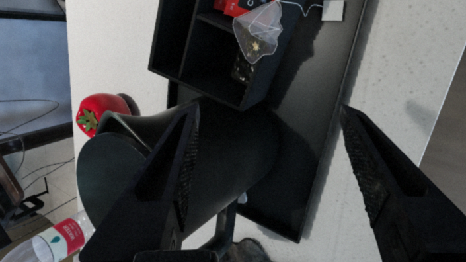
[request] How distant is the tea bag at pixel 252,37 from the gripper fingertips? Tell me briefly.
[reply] roughly 14.4 centimetres
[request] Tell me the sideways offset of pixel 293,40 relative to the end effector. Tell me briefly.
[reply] Roughly 4.6 centimetres to the right for pixel 293,40.
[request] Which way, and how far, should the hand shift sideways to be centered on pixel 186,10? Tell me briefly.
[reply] Just about 7.4 centimetres to the left.
